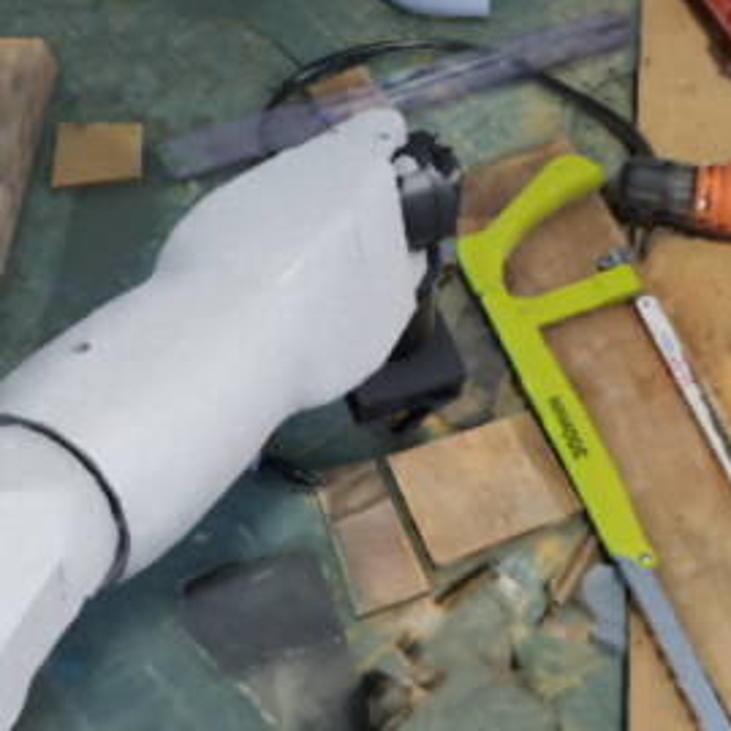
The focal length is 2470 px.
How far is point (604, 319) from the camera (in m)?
1.575
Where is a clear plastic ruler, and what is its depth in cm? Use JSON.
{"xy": [539, 55], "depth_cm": 168.3}
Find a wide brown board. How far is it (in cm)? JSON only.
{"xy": [623, 395], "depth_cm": 154.7}
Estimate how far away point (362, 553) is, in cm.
147.4
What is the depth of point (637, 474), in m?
1.518
